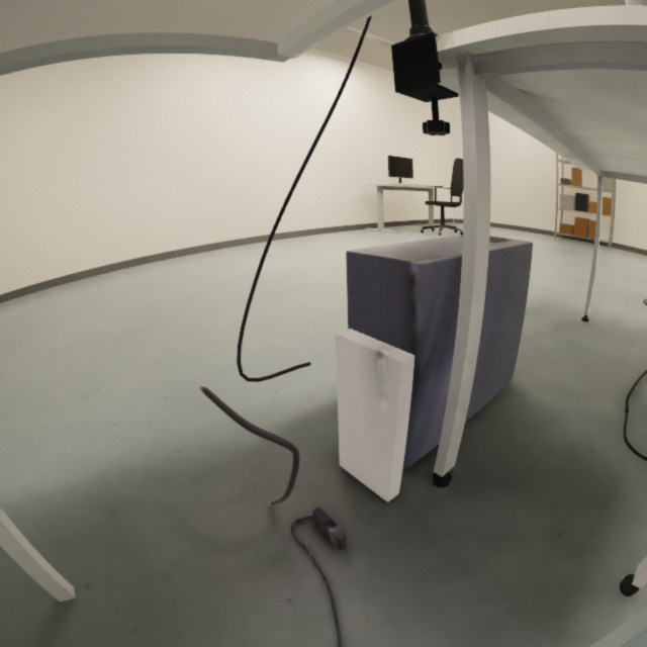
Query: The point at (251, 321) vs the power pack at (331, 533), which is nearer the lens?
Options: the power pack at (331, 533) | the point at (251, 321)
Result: the power pack at (331, 533)
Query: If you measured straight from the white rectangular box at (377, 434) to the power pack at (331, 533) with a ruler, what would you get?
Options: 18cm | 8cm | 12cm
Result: 18cm
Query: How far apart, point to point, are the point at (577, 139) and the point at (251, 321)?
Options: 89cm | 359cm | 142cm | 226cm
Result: 142cm
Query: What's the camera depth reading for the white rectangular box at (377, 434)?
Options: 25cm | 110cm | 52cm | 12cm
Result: 52cm
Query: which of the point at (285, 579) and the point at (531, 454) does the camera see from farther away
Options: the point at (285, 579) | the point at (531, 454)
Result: the point at (531, 454)
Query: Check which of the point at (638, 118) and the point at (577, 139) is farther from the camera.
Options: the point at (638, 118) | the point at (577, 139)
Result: the point at (577, 139)
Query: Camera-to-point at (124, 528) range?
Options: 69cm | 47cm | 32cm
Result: 47cm
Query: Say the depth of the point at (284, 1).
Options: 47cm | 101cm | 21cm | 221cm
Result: 21cm
